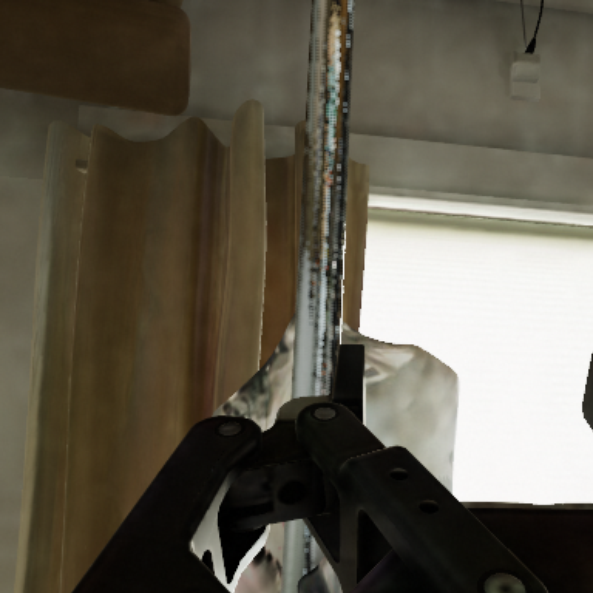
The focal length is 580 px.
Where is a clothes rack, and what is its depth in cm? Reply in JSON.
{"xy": [332, 16], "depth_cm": 32.5}
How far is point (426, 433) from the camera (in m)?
0.327
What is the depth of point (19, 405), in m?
1.205
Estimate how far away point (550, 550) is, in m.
0.088
